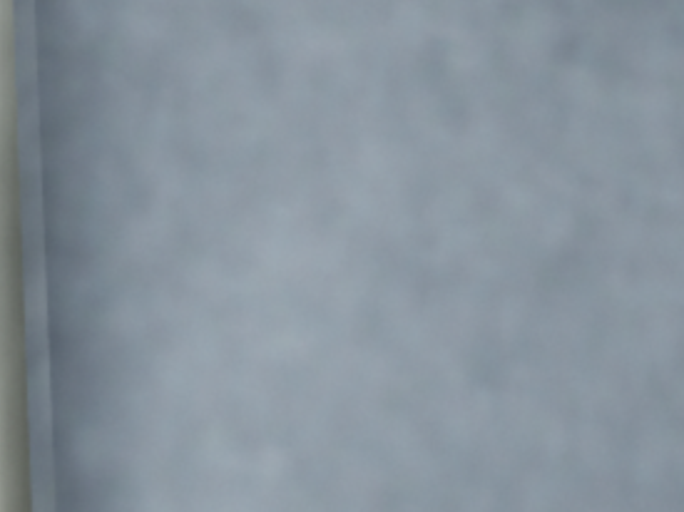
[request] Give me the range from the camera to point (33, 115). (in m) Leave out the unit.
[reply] 0.135
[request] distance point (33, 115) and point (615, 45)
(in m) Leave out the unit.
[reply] 0.038
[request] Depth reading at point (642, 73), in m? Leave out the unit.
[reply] 0.143
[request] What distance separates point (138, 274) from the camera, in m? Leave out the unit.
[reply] 0.133
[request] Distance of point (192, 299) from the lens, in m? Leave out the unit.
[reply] 0.133
